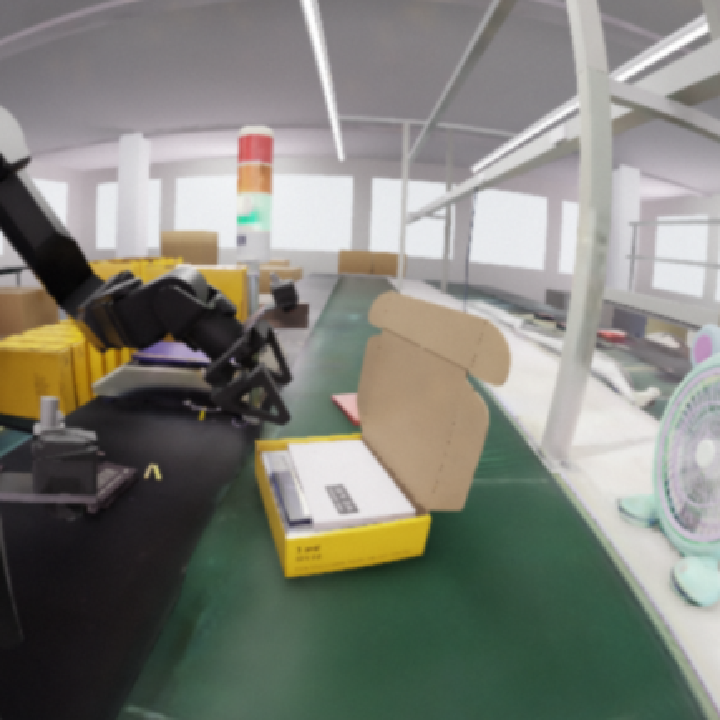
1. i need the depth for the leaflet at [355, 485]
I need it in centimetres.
The leaflet at [355, 485] sits about 45.8 cm away.
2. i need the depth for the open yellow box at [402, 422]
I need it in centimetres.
The open yellow box at [402, 422] sits about 47.5 cm away.
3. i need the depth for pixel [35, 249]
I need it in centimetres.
Pixel [35, 249] sits about 49.5 cm away.
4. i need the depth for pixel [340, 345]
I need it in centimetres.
Pixel [340, 345] sits about 130.0 cm away.
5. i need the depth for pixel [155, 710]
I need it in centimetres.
Pixel [155, 710] sits about 19.9 cm away.
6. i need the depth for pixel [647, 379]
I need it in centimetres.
Pixel [647, 379] sits about 117.8 cm away.
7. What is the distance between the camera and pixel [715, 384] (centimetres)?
Approximately 39.5 cm.
